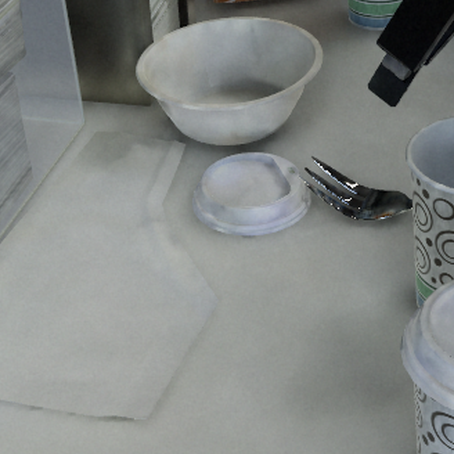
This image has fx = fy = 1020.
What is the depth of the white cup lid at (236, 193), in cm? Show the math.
Actual span ≈ 8.9 cm
Edges: (194, 193), (310, 193)
Span in pixels = 310 - 194 = 116 px
Depth = focal length × actual span / span in pixels = 1020 × 8.9 / 116 = 78.3 cm
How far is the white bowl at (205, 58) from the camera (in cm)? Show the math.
Actual span ≈ 13.9 cm
Edges: (138, 80), (310, 80)
Span in pixels = 310 - 138 = 172 px
Depth = focal length × actual span / span in pixels = 1020 × 13.9 / 172 = 82.4 cm
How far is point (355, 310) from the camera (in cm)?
68.9
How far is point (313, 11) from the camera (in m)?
1.019
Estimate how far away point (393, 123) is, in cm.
85.1
